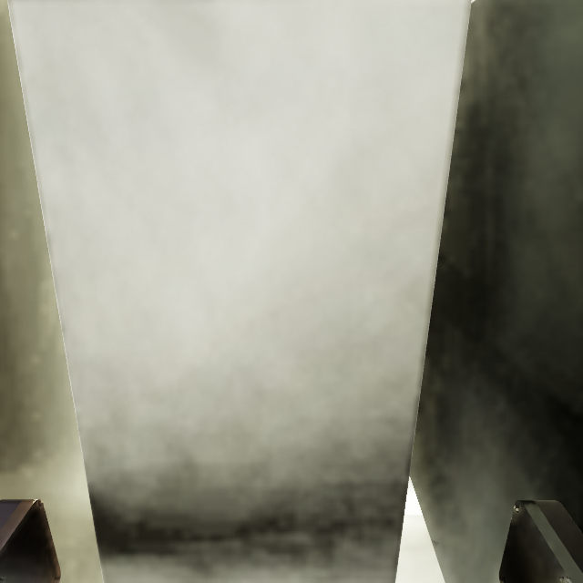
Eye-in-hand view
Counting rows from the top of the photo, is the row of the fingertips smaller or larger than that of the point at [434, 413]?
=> Larger
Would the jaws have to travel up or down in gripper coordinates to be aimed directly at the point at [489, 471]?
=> Down
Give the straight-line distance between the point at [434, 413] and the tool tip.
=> Approx. 15.0 centimetres
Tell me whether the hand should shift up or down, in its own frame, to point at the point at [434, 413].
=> Down
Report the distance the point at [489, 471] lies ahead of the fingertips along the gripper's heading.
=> Approx. 5.4 centimetres
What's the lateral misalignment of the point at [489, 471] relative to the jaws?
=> 7.4 centimetres to the right
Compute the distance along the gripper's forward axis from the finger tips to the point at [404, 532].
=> Approx. 13.4 centimetres
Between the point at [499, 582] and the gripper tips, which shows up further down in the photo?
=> The point at [499, 582]
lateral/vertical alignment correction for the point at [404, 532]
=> 7.3 centimetres to the right, then 16.8 centimetres down
